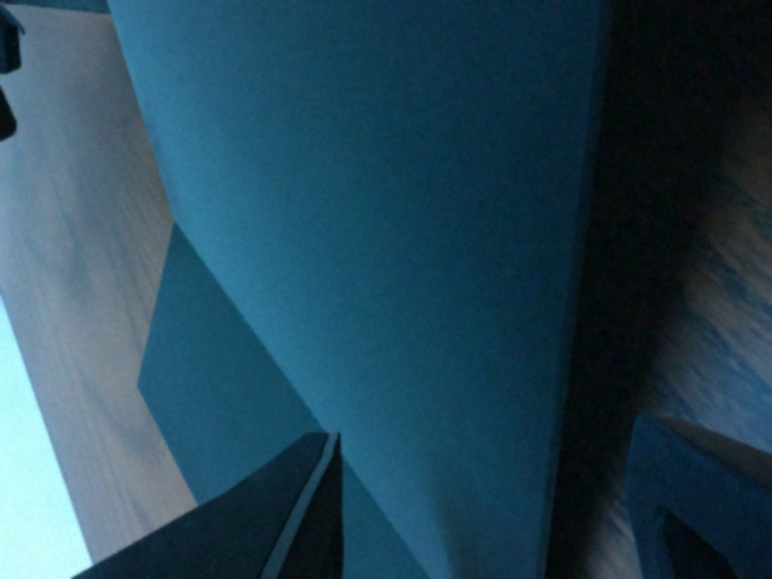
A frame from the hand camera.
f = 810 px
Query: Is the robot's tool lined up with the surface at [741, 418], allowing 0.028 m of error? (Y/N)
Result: N.
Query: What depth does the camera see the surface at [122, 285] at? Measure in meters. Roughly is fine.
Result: 0.34 m.
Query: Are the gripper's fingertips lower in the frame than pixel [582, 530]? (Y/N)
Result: N.
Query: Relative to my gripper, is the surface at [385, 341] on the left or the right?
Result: Left.
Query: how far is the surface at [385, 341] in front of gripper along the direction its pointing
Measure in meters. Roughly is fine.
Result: 0.03 m.
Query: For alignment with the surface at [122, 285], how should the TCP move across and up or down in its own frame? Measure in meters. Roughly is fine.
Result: 0.13 m left, then 0.07 m down.
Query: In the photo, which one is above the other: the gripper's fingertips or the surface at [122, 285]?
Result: The surface at [122, 285].
